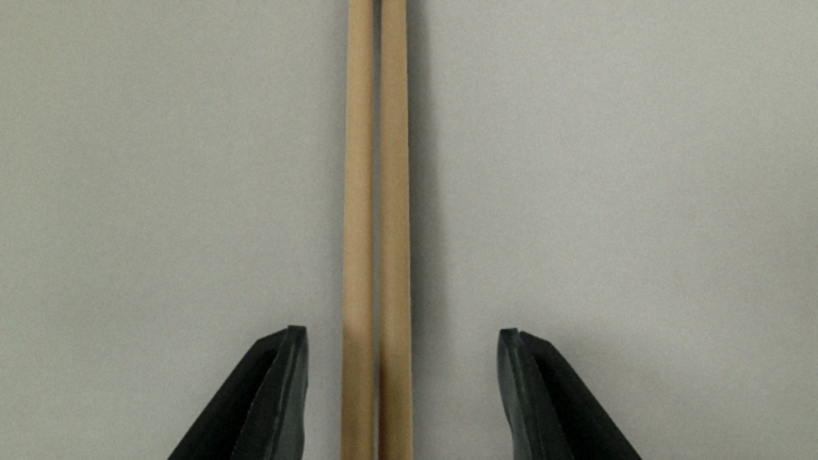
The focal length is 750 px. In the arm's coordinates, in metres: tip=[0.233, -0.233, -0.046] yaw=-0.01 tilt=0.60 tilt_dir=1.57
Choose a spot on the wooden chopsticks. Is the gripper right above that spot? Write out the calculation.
Wooden chopsticks: pixel (359, 206)
Going straight down, the gripper lands at: (405, 357)
Gap right in the image ≈ -0.008 m
Gap up in the image ≈ 0.029 m
Image right, in the arm's axes = (cos(yaw), sin(yaw)) = (cos(-0.01), sin(-0.01)) = (1.000, -0.010)
Image up, in the arm's axes = (-sin(yaw), cos(yaw)) = (0.010, 1.000)
Move = gap right * image right + gap up * image up = -0.008 * (1.000, -0.010) + 0.029 * (0.010, 1.000) = (-0.008, 0.029) m
Target = tip + move = (0.233, -0.233) + (-0.008, 0.029) = (0.225, -0.204) m
Distance to move = sqrt((-0.008)^2 + 0.029^2) = 0.030 m
Lined up (within 0.02 m)? 0.030 >= 0.02, so no
